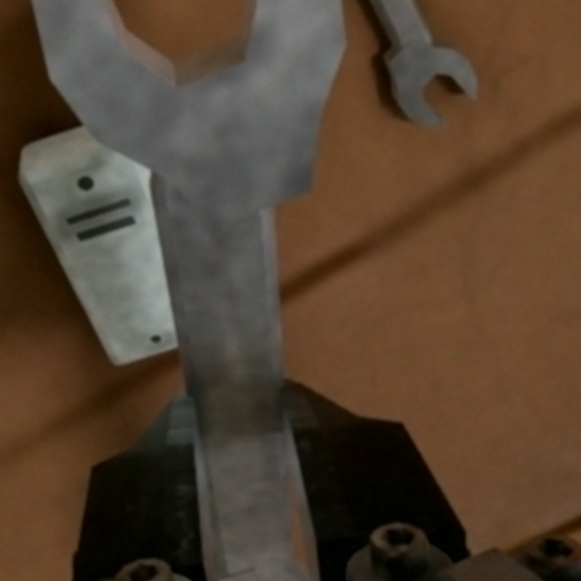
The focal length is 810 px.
[request] Estimate how far the grey spanner @ (x=261, y=89) lies from pixel (x=48, y=183) in the physical scene. (in centimetres) Leave out the unit.
[reply] 5.6
[request] Which is the more faraway one, pixel (x=48, y=183) or the grey spanner @ (x=261, y=89)?
[reply] pixel (x=48, y=183)
[request] what is distance of pixel (x=140, y=282) to the camera
(in centimetres) Leave out the unit.
[reply] 15.3
[request] How much extra depth does pixel (x=275, y=565) have over pixel (x=314, y=131)? (in centimetres) Leave out the unit.
[reply] 6.6
[request] How far into the scene is pixel (x=356, y=491), counting from the camera? (in centimetres) Leave out the unit.
[reply] 9.1
[request] What's the distance from my viewpoint to pixel (x=332, y=541)? (in centimetres) Leave out the unit.
[reply] 8.1
[request] How far back from the lens is pixel (x=190, y=298)? (in centimetres) Leave out the unit.
[reply] 11.5
